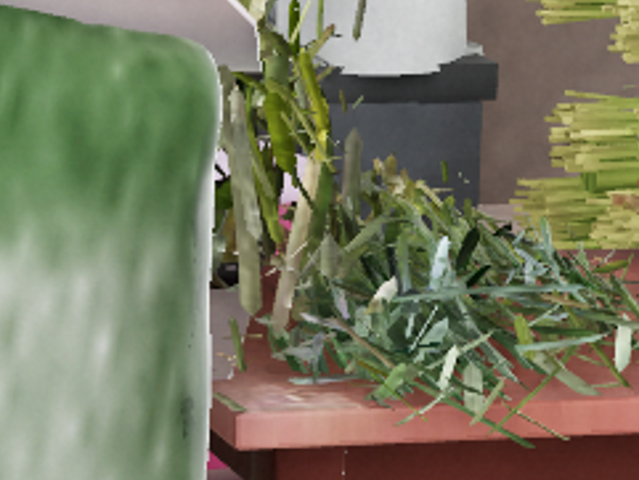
Query: I want to know how far pixel (298, 258) is from the camera.
Result: 2.17 m.
Query: As seen in the photo, which lies farther from the camera: pixel (141, 478) or pixel (420, 99)?
Result: Pixel (420, 99).
Query: Depth to pixel (83, 364), please.
Result: 1.94 m.
Query: How far off is pixel (75, 157) from whoever took this picture?
Result: 1.92 m.
Query: does pixel (383, 200) exceed 1 m in distance from the camera
Result: Yes.
Query: How far do you reckon pixel (383, 200) is from pixel (75, 157)?
Result: 0.50 m.
Query: Distance from pixel (141, 478) to pixel (531, 351)?
Result: 0.24 m.
